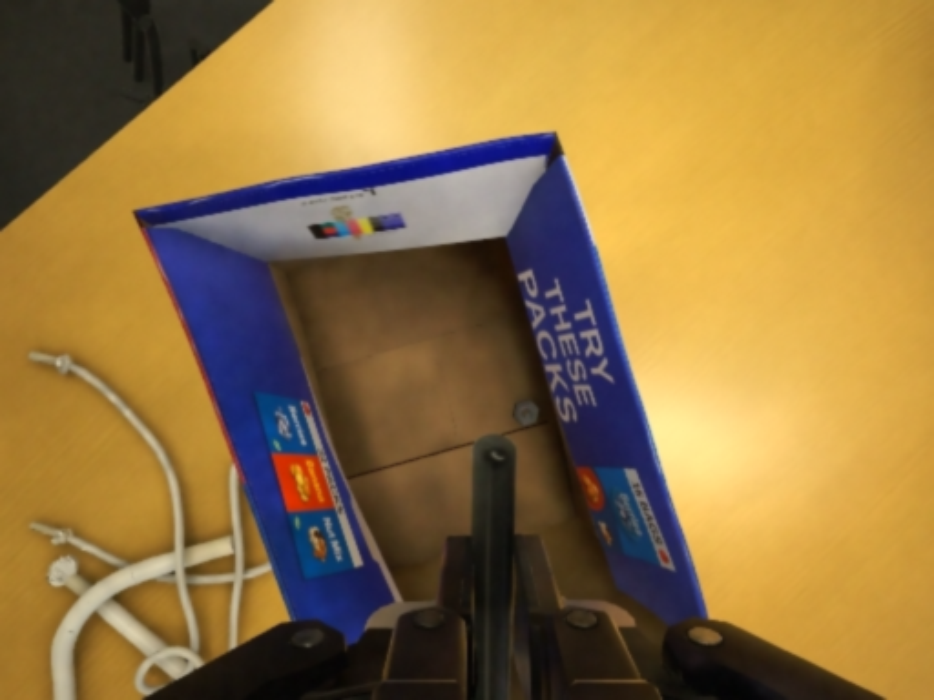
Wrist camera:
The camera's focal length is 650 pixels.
Q1. The thin white rope at (194, 649), relative to the gripper: left side or right side?
A. left
B. right
A1. A. left

Q2. left or right of the jaws: the curved thick white rope at (77, 611)
A. left
B. right
A2. A. left

